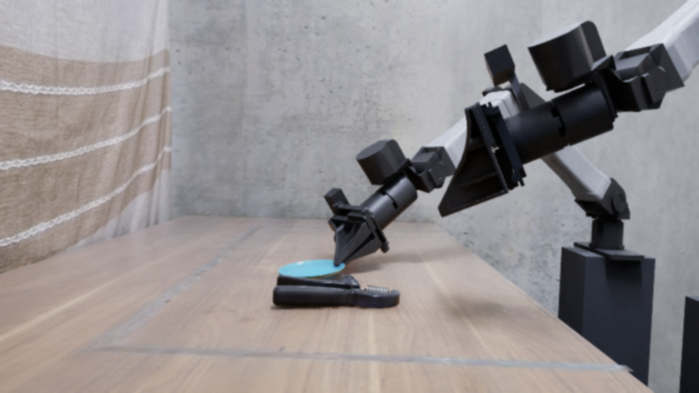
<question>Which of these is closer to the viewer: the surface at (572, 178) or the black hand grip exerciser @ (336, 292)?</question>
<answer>the black hand grip exerciser @ (336, 292)</answer>
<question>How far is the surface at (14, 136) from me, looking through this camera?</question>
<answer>around 85.8 cm</answer>
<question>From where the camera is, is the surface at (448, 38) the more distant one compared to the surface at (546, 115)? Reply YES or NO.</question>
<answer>YES</answer>
